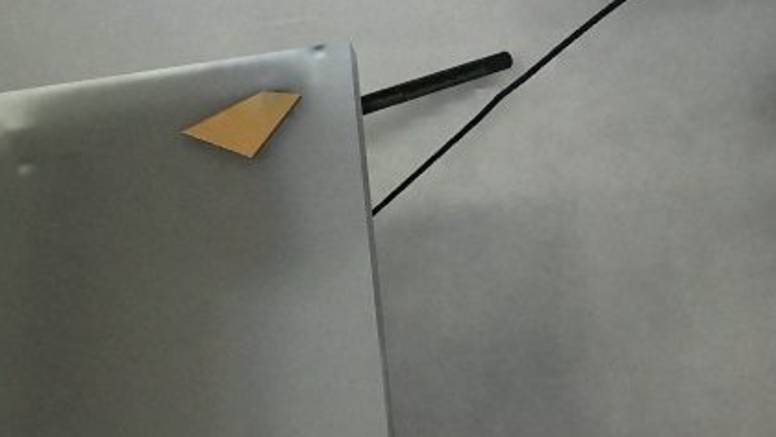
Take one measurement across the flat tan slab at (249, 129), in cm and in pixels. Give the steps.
Actual size ≈ 3.2 cm
Edge pixels: (237, 104), (260, 151)
Size in the image = √((260 - 237)² + (151 - 104)²) = 52 px
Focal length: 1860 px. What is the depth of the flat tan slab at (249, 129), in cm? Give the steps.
Depth = focal length × actual size / size in the image = 1860 × 3.2 / 52 = 114.5 cm
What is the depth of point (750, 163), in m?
1.785
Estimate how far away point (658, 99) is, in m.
1.813
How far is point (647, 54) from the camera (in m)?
1.829
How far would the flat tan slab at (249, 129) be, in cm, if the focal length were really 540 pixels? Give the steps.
Depth = focal length × actual size / size in the image = 540 × 3.2 / 52 = 33.2 cm
